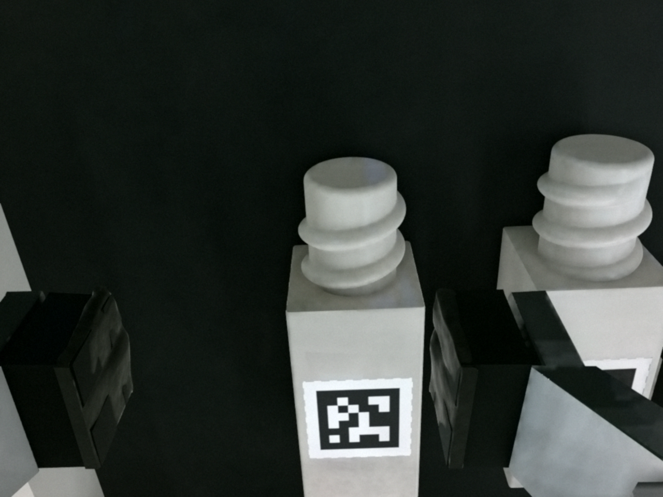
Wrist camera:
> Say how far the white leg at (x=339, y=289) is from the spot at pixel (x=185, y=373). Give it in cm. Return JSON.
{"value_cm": 6.8}
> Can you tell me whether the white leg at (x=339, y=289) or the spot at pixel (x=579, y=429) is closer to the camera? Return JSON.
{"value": "spot at pixel (x=579, y=429)"}
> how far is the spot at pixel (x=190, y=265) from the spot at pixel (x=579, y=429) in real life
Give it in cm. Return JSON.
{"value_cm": 11.5}
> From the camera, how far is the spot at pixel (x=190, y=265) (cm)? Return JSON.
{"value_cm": 16.0}
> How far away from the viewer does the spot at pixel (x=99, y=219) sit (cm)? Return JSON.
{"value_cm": 15.3}
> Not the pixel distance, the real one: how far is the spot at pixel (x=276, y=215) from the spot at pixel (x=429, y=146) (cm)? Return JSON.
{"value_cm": 4.1}
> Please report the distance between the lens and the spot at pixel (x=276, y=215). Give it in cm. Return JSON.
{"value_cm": 15.3}
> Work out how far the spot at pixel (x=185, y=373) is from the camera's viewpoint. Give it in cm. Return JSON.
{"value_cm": 17.8}
